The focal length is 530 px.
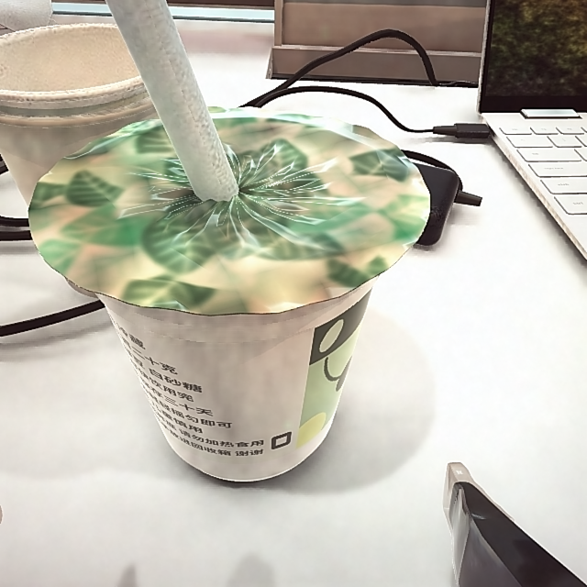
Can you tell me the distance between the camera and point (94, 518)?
16.3 cm

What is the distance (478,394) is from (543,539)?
5.5 centimetres

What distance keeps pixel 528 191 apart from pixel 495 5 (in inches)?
5.41

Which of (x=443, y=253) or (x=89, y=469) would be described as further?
(x=443, y=253)

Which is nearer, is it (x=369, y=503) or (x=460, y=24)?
(x=369, y=503)

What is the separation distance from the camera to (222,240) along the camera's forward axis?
11.3cm

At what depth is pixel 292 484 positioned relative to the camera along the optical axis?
17.3 centimetres

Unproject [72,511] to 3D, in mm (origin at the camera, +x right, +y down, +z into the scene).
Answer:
(-68, 68, 164)

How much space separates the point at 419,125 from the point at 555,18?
0.11 meters

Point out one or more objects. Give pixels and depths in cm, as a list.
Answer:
- white straw [214,182]: 12.2 cm
- black cable plug [460,130]: 35.3 cm

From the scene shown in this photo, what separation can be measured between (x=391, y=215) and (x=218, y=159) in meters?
0.04

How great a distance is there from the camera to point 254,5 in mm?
527

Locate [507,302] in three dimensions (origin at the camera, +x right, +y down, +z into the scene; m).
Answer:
(0.097, 0.004, 0.241)

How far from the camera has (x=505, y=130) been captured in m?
0.35

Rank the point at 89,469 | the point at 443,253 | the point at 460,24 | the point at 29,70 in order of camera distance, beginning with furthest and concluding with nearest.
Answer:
1. the point at 460,24
2. the point at 443,253
3. the point at 29,70
4. the point at 89,469

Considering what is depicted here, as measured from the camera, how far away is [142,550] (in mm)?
156

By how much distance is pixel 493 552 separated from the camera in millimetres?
82

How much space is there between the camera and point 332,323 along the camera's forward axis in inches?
4.73
